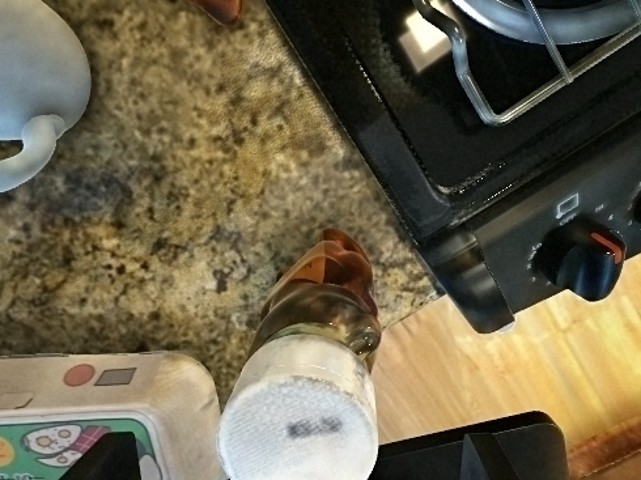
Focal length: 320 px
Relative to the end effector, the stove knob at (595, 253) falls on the right.
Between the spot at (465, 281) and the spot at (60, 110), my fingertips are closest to the spot at (465, 281).
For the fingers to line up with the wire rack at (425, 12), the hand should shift fifty-three millimetres to the right.
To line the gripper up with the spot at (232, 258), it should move sixty-four millimetres to the left and twenty-four millimetres up.
